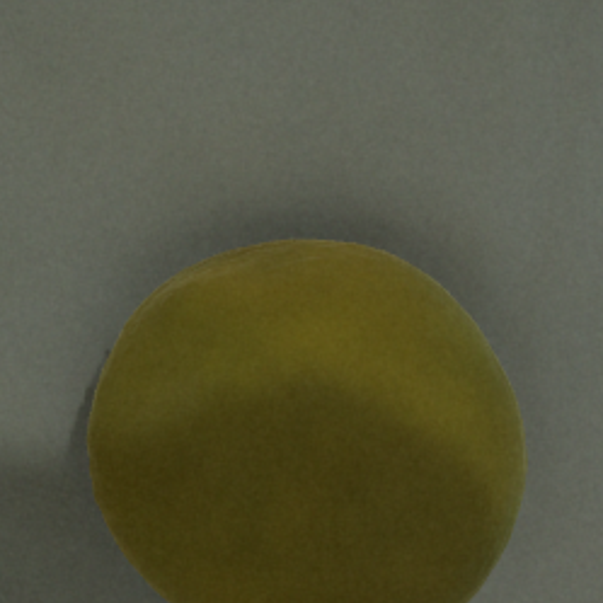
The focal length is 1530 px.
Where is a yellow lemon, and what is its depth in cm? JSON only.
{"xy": [388, 468], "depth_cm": 22.6}
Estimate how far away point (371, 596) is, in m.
0.235
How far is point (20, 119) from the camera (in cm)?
25.8
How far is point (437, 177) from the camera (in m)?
0.263
